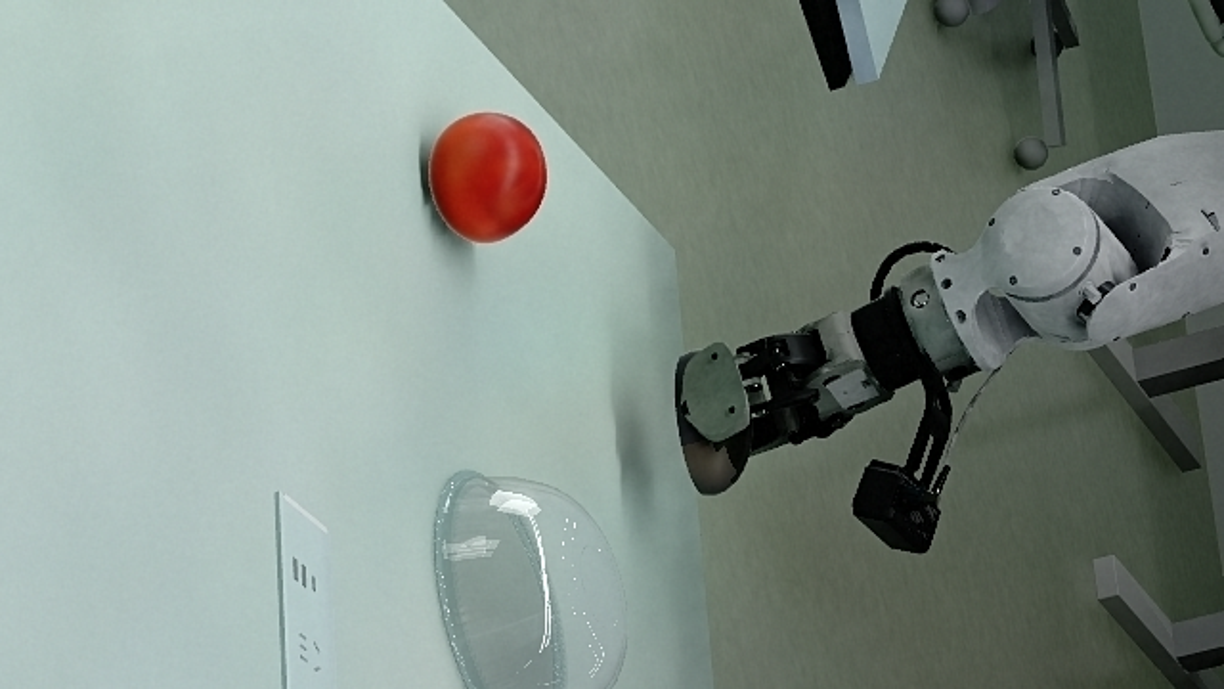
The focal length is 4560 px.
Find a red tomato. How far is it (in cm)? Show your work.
Position in the image: (484, 167)
Opposite edges: (487, 111), (487, 243)
Span in the image = 243 - 111 = 132 px
True span ≈ 7.9 cm
Distance = focal length × true span / span in the image = 4560 × 7.9 / 132 = 272.9 cm
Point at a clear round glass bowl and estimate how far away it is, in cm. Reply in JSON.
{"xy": [505, 538], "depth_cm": 258.6}
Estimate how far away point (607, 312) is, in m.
2.967
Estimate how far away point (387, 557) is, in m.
2.524
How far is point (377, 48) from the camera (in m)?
2.707
